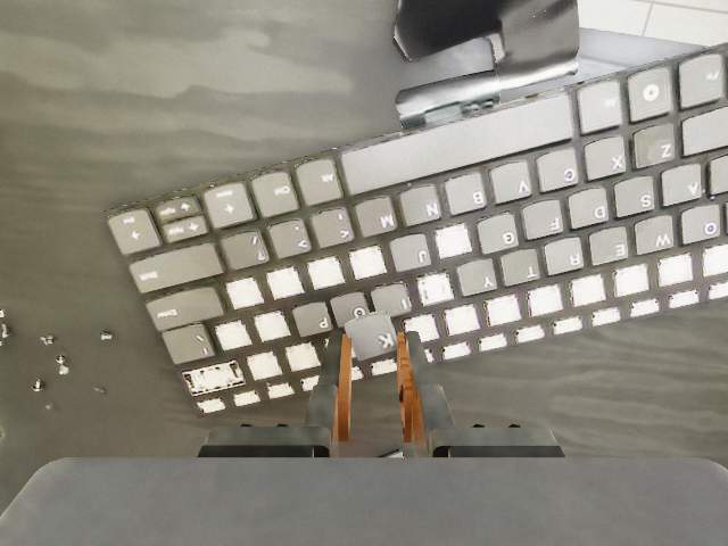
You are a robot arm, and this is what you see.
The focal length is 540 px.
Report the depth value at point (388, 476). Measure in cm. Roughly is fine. 10
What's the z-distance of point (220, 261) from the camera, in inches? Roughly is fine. 9
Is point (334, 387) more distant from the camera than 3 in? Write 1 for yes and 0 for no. 1
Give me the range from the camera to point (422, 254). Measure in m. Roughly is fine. 0.23
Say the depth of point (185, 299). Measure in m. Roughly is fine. 0.24
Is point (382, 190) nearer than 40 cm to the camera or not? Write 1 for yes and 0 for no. 1
